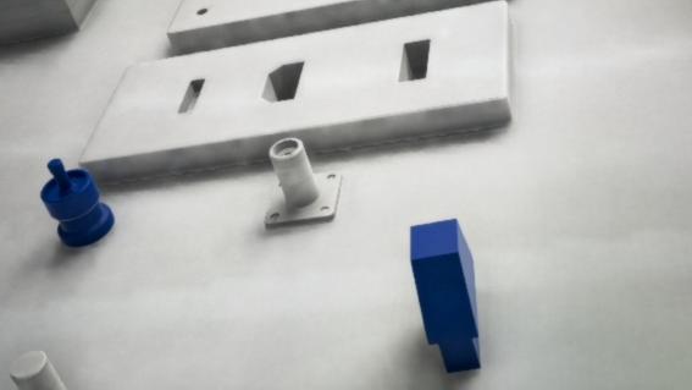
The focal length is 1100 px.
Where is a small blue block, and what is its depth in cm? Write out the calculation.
Location: (452, 305)
Edge pixels: (435, 222), (461, 371)
Span in the image = √((461 - 435)² + (371 - 222)²) = 151 px
Physical span ≈ 2.9 cm
Distance from the camera = focal length · physical span / span in the image = 1100 · 2.9 / 151 = 21.1 cm
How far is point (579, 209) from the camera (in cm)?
23.9
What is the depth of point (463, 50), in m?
0.290
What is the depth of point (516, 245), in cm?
23.5
